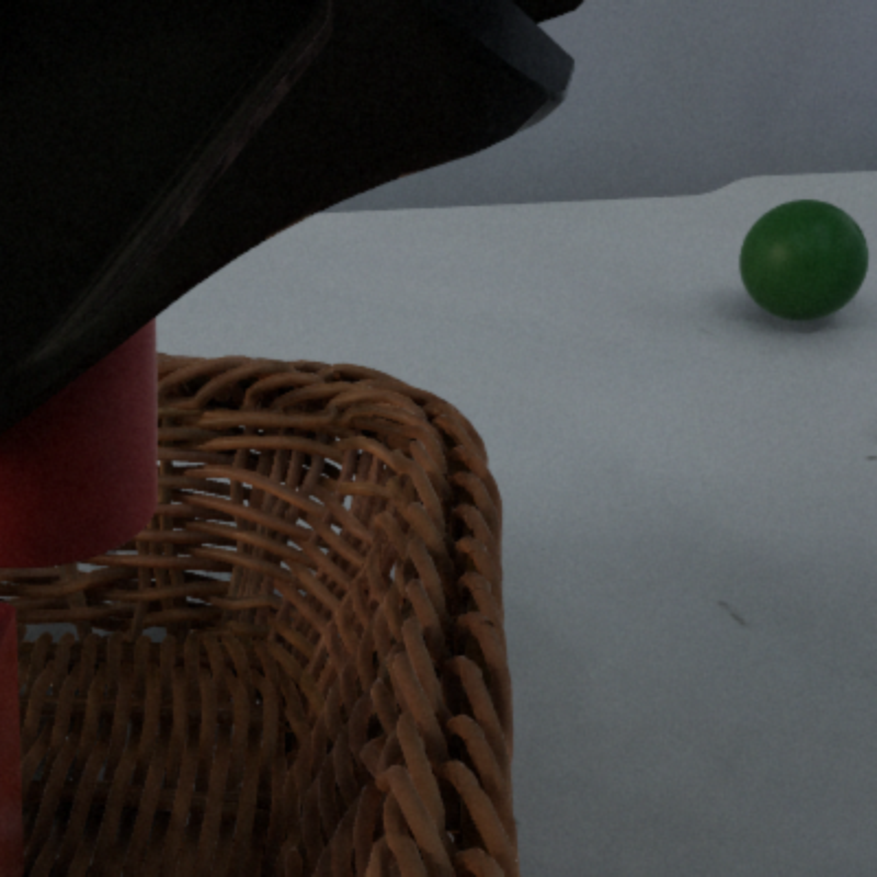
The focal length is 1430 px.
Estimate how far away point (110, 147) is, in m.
0.12
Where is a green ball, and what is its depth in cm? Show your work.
Location: (814, 272)
Edges: (803, 200), (803, 322)
Apparent size = 322 - 200 = 122 px
Physical size ≈ 4.4 cm
Distance from the camera = focal length × physical size / apparent size = 1430 × 4.4 / 122 = 51.6 cm
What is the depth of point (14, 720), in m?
0.21
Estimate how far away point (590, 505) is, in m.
0.39
